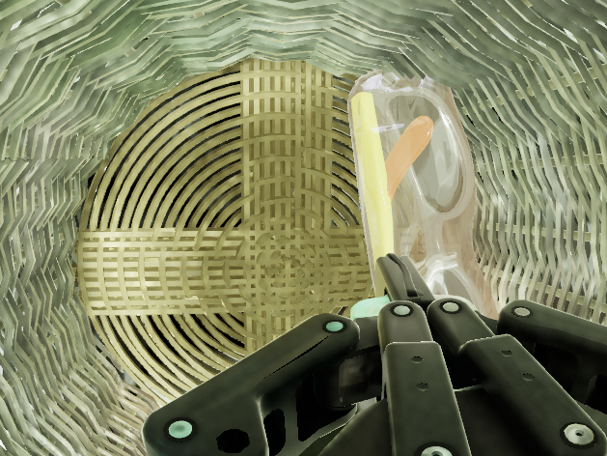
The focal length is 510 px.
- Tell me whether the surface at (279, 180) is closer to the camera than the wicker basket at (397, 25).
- nope
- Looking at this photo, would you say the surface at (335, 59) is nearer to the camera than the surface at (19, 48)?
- nope
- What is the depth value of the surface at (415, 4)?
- Seen from the camera, the surface at (415, 4) lies at a depth of 13.0cm.
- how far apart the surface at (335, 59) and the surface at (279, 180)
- The distance of the surface at (335, 59) from the surface at (279, 180) is about 5.6cm.
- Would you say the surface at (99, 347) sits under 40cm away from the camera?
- yep
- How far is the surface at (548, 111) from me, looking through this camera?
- The range from the camera to the surface at (548, 111) is 14.0cm.
